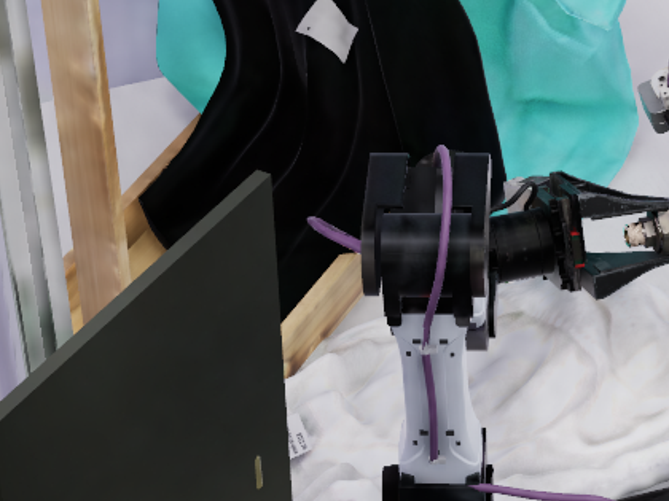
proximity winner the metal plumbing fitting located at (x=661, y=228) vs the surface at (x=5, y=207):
the surface at (x=5, y=207)
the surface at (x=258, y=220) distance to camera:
1.8m
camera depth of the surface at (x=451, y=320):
2.3m
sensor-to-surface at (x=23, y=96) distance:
1.7m
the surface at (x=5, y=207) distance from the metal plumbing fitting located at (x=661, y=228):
0.9m
